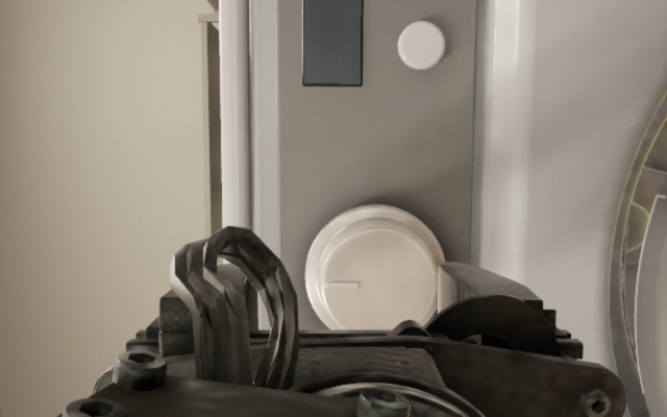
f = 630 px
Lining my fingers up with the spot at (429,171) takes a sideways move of 2.9 cm to the right.
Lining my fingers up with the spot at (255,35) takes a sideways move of 3.2 cm to the left.
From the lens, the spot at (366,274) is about 20.7 cm away.
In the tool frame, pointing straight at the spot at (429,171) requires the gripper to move up.
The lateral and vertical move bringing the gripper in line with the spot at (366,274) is 0.6 cm to the right and 0.6 cm up.
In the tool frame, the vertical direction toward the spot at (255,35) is up.
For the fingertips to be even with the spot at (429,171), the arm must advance 4.1 cm.
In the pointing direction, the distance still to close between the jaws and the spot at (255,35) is 4.2 cm.
